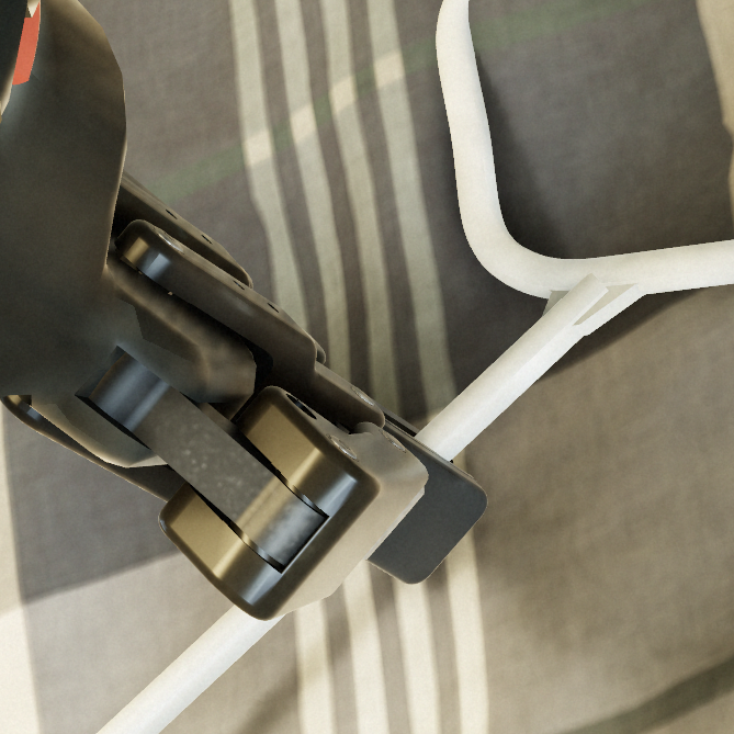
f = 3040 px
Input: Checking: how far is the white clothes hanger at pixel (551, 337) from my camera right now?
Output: Roughly 52.7 cm
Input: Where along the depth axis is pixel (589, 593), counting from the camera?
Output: Roughly 51.7 cm
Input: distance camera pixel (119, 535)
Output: Roughly 59.0 cm
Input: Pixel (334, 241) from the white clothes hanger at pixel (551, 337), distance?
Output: Roughly 7.6 cm
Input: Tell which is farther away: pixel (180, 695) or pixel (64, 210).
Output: Pixel (180, 695)
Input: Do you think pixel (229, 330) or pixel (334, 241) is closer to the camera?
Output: Pixel (229, 330)
